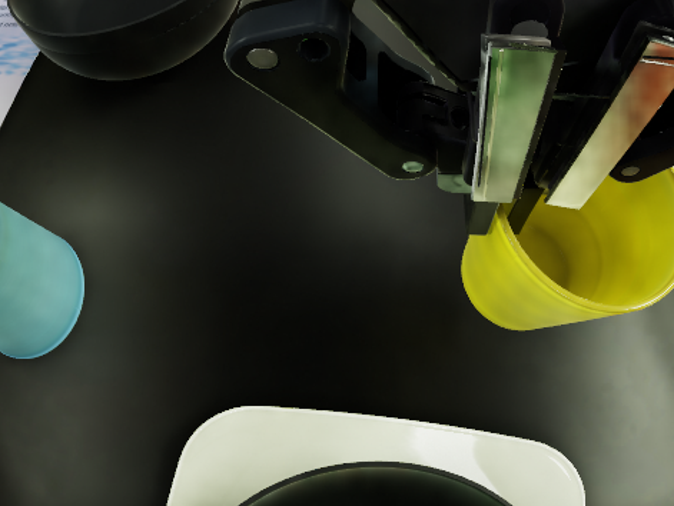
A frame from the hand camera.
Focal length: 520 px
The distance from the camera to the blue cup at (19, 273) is 0.214 m.
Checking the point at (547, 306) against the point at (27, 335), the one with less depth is the point at (547, 306).
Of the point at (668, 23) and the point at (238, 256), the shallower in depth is the point at (668, 23).
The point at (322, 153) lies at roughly 0.310 m from the camera.
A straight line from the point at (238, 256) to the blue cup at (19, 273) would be 0.119 m long.
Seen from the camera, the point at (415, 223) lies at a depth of 0.295 m.
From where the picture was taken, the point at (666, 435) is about 0.251 m away.
